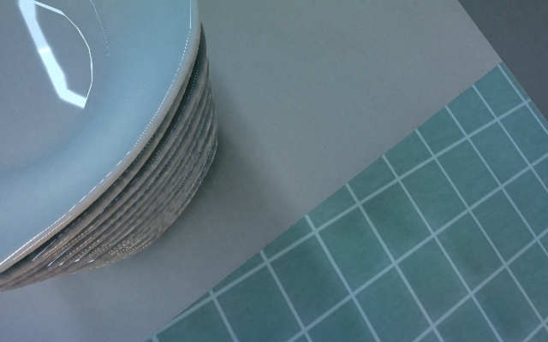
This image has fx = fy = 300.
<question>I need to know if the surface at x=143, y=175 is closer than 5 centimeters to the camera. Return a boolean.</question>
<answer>False</answer>
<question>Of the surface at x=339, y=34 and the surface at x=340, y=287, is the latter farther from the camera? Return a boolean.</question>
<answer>False</answer>
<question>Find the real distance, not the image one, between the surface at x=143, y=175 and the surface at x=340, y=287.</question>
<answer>16.1 centimeters</answer>
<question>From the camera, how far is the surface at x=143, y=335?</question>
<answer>17.4 centimeters</answer>
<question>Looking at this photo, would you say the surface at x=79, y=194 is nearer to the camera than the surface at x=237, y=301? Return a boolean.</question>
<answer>True</answer>
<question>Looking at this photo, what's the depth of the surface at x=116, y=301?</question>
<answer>17.6 centimeters</answer>
